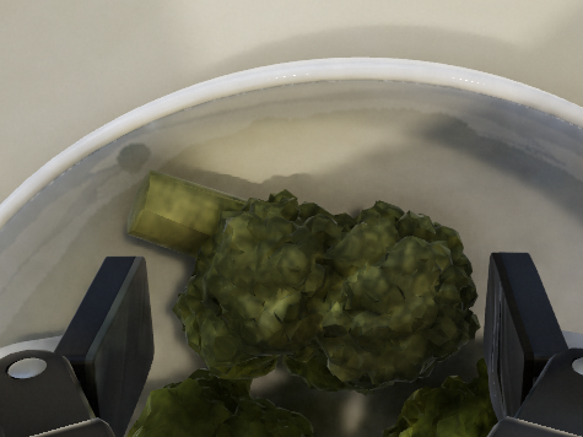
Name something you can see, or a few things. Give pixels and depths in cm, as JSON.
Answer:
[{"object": "broccoli floret", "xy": [335, 293], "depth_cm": 18.3}]

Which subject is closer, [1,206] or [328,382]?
[1,206]

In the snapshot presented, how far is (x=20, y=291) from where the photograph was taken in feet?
0.654

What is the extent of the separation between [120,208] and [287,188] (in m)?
0.035

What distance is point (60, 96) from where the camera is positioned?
0.714 feet

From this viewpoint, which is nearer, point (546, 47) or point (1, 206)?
point (1, 206)

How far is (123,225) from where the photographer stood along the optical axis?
0.205 meters

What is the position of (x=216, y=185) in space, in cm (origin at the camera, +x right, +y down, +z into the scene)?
(-1.6, -0.7, 20.5)

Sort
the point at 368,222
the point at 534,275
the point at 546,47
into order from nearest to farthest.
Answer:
1. the point at 534,275
2. the point at 368,222
3. the point at 546,47

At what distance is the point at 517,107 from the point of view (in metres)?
0.171

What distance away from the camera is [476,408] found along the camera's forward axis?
198 mm

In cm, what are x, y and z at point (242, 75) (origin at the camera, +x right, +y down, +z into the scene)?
(-0.8, -2.3, 15.5)

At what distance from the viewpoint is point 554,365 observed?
0.129 m

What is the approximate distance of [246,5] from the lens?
8.15 inches

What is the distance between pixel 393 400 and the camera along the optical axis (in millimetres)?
232

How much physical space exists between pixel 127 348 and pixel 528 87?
0.256 feet

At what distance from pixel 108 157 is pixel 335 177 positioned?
0.050m

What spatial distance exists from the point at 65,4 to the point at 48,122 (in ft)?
0.088
